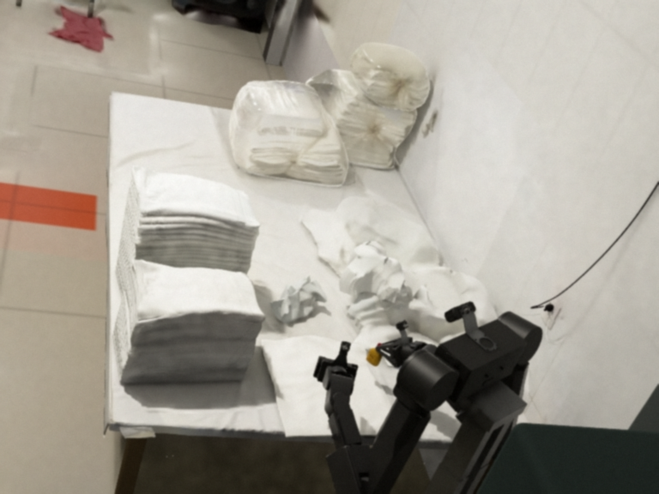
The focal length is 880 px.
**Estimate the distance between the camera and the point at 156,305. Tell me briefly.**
About 2.44 m from the camera.

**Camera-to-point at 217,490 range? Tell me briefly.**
Maybe 3.20 m.

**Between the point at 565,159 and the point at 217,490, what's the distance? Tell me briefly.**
Best guess: 1.69 m.

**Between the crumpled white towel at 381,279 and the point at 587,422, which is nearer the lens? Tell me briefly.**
The point at 587,422, I think.

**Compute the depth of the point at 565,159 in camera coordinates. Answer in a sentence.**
I'd estimate 2.92 m.

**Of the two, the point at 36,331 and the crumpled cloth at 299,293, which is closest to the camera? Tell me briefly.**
Looks like the crumpled cloth at 299,293.

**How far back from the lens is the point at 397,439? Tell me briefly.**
About 2.21 m.

